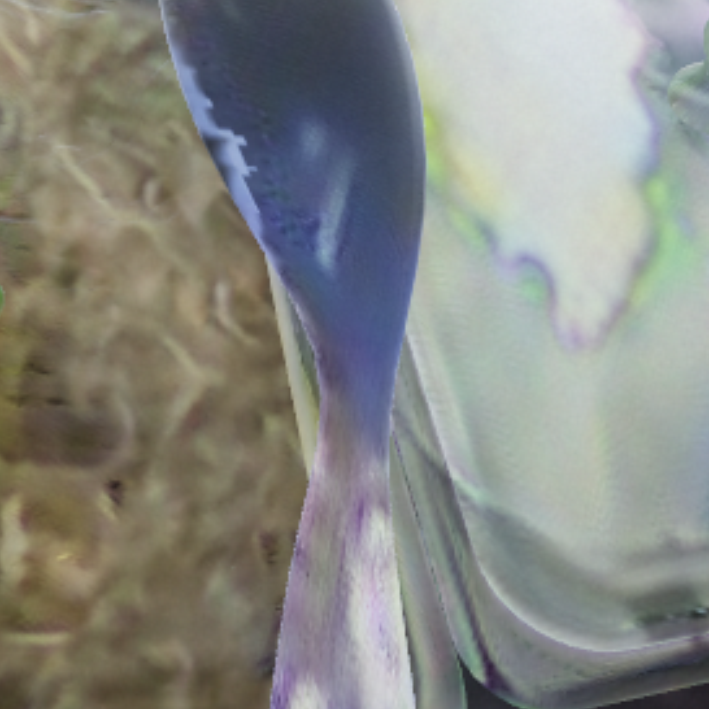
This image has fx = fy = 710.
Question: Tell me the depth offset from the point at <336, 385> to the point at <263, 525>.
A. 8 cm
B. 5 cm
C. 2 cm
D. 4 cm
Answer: B. 5 cm

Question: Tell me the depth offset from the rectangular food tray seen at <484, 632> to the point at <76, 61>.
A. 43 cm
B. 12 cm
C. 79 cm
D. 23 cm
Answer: B. 12 cm

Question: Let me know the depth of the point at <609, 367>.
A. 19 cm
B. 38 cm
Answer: A. 19 cm

